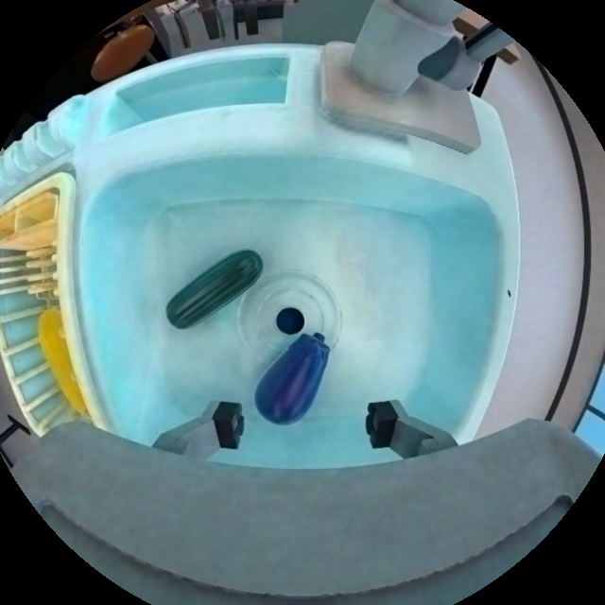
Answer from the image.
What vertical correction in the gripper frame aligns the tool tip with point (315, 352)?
Go 2.3 cm up.
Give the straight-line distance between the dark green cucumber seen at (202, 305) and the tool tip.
Approximately 7.7 cm.
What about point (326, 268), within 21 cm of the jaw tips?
yes
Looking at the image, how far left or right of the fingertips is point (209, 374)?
6.6 cm left or so.
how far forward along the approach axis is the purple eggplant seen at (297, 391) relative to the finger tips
1.5 cm more.
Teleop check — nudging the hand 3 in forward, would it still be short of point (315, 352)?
no
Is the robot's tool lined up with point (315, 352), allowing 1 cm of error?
no
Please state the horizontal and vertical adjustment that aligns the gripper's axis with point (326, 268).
It's 1.4 cm right and 6.8 cm up in the gripper's frame.
